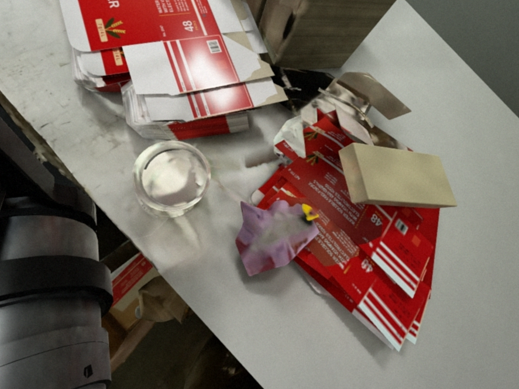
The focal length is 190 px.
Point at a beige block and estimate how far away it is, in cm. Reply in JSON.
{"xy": [380, 166], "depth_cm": 28.6}
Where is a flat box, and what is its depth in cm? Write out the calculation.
Position in the image: (217, 97)
Edges: (148, 110), (283, 91)
Size in the image = sqrt((283 - 148)^2 + (110 - 91)^2) = 136 px
Real size: about 20.2 cm
Depth = focal length * real size / size in the image = 190 * 20.2 / 136 = 28.2 cm
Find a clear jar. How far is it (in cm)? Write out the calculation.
Position in the image: (183, 181)
Edges: (171, 140), (171, 211)
Size in the image = 211 - 140 = 71 px
Real size: about 9.1 cm
Depth = focal length * real size / size in the image = 190 * 9.1 / 71 = 24.4 cm
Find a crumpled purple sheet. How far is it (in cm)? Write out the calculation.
Position in the image: (261, 252)
Edges: (235, 238), (315, 236)
Size in the image = sqrt((315 - 235)^2 + (238 - 236)^2) = 80 px
Real size: about 11.7 cm
Depth = focal length * real size / size in the image = 190 * 11.7 / 80 = 27.8 cm
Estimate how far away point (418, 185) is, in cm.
29.6
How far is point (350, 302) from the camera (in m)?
0.320
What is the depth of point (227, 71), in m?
0.293
